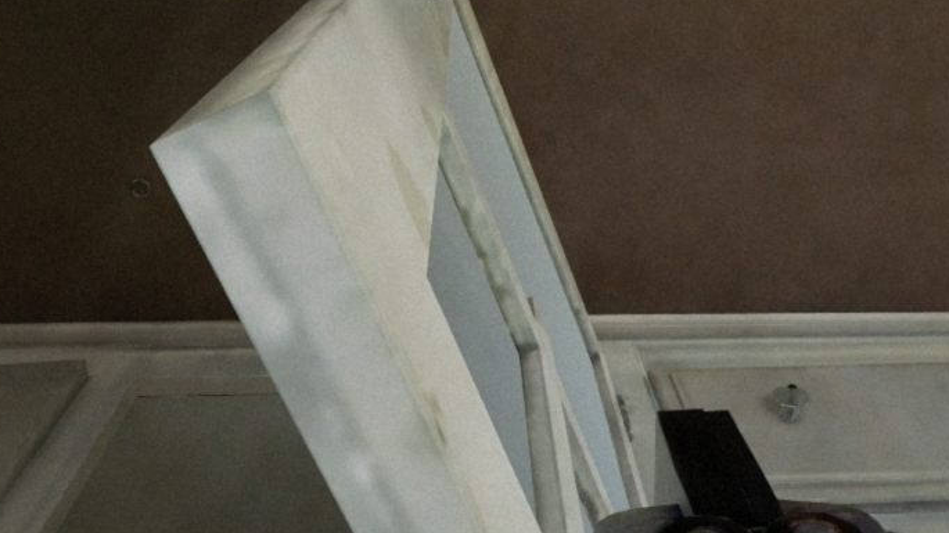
Q1. Do I correct left or right to get aligned with the white glass cabinet door at (402, 144)?
A1. left

Q2. how far up or down should you move the gripper, in its own frame, to line up on the spot at (201, 108)? [cm] Use signs: + is down.
A2. -4.8

Q3. If we only count the gripper's forward direction, how far is the white glass cabinet door at (402, 144) from the fingertips? [cm]
A3. 15.0

Q4. Approach-axis distance from fingertips to the spot at (540, 375), please. [cm]
A4. 26.7

Q5. gap between jaw tips and the spot at (445, 162)? [cm]
A5. 29.2

